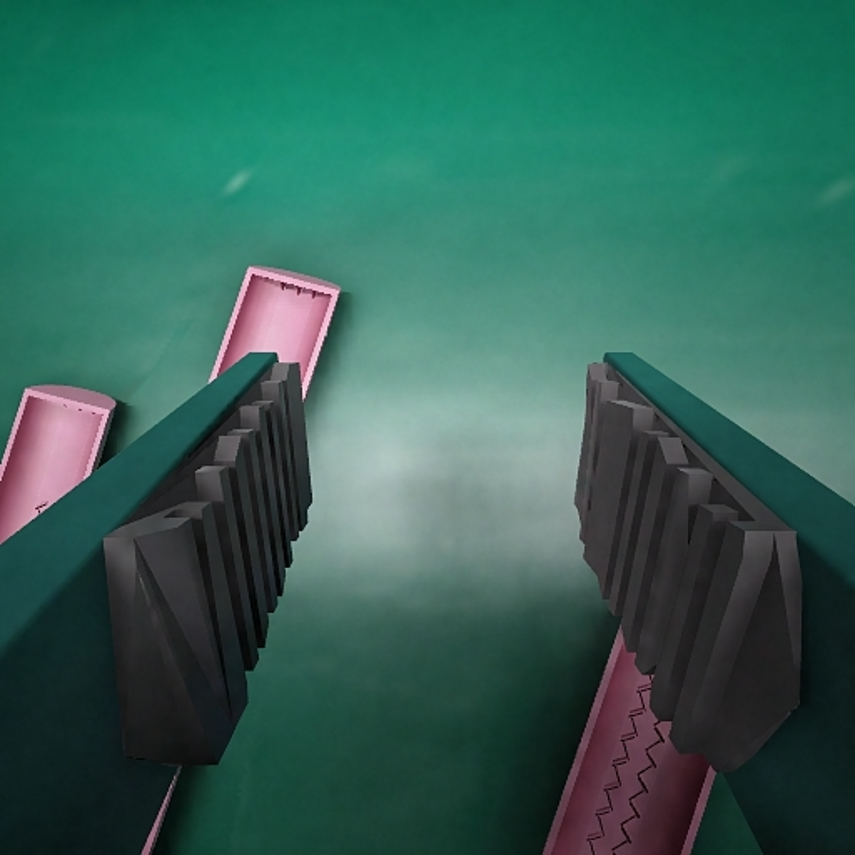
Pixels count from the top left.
[request] Is the target, the surface at (313, 804), left or right of where the fingers are?
[reply] Left
[request] Estimate the left/right move needed to align the gripper with the surface at (615, 87). Roughly is fine.
[reply] Right 0.05 m
[request] Q: in the tool frame, how should the end effector translate to align with the surface at (424, 84)? Roughly is fine.
[reply] Left 0.00 m, up 0.06 m
[request] Depth estimate for the surface at (615, 87), please. Roughly is fine.
[reply] Approximately 0.16 m
[request] in the cam frame, jaws up or down toward the surface at (615, 87)
[reply] Up
[request] Moving forward 0.05 m along where it's aimed, does the hand stay short of the surface at (424, 84)?
[reply] Yep
